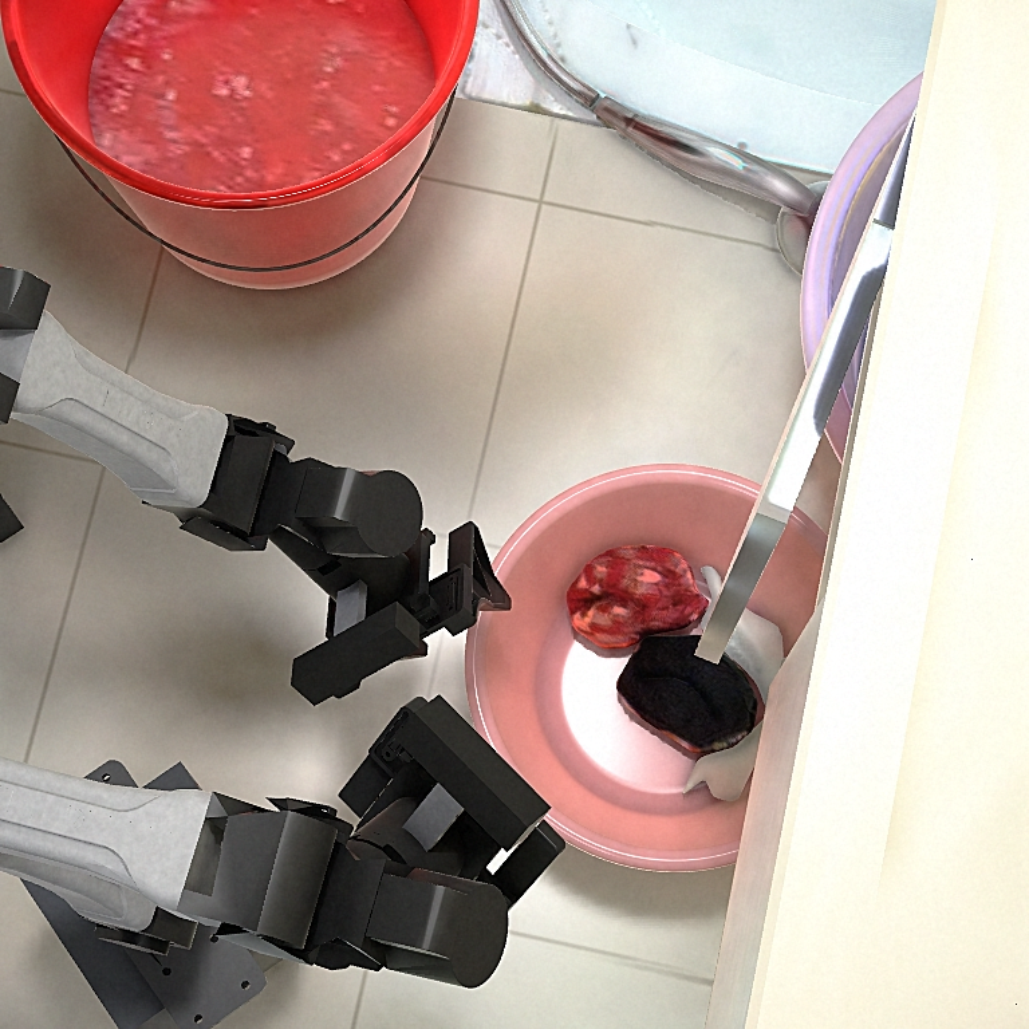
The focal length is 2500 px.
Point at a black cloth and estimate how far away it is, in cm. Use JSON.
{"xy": [671, 705], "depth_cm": 195.9}
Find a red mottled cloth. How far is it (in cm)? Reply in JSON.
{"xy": [641, 608], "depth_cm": 198.0}
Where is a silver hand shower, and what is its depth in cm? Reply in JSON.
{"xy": [787, 194], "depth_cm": 205.6}
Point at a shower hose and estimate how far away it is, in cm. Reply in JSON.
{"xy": [520, 20], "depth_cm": 214.3}
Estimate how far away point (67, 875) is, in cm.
154.9
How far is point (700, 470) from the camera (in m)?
1.93
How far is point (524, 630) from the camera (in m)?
1.97
